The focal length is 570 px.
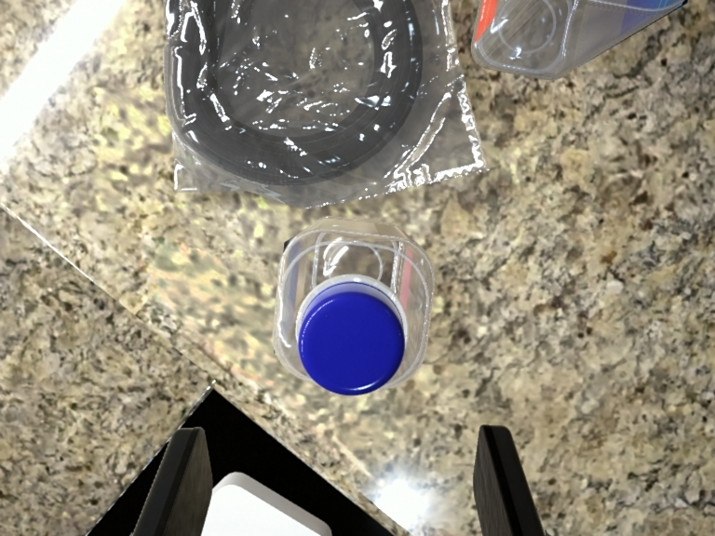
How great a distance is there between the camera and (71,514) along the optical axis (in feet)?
1.183

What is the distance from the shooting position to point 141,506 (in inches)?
44.43

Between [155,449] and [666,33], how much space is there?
39.0 centimetres

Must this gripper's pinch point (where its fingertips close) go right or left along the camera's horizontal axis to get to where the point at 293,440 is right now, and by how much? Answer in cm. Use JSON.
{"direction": "left", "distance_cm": 3.6}

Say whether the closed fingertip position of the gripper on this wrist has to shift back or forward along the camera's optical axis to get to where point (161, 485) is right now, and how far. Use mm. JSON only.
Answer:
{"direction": "back", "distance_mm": 26}

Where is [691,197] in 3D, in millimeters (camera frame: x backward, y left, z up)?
(-333, -196, 41)

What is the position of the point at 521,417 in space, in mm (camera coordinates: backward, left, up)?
(-351, -101, -92)

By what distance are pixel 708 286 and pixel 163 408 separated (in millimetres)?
339

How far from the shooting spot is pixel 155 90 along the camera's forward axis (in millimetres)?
326

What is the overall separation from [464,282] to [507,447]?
22.4 cm

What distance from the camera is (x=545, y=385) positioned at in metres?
0.349

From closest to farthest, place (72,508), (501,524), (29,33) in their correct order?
(501,524), (29,33), (72,508)

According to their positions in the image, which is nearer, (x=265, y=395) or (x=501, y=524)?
(x=501, y=524)

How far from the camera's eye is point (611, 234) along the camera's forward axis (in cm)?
33.6

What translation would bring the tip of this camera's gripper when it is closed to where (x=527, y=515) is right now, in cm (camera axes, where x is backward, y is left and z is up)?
(3.3, -3.5, -0.4)

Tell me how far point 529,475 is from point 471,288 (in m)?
0.125

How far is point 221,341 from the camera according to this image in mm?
345

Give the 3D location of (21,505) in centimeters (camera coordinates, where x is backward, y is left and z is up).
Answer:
(-36.0, 21.2, -15.0)

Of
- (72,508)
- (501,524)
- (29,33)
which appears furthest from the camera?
(72,508)

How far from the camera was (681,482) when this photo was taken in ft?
1.170

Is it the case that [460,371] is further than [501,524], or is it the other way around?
[460,371]

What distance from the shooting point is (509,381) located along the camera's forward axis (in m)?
0.348

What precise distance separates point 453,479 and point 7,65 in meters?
0.361

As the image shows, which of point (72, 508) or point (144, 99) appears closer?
point (144, 99)

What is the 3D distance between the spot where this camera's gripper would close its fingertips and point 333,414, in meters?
0.218

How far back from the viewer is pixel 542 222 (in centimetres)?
33.6

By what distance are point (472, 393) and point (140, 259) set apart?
21.6cm
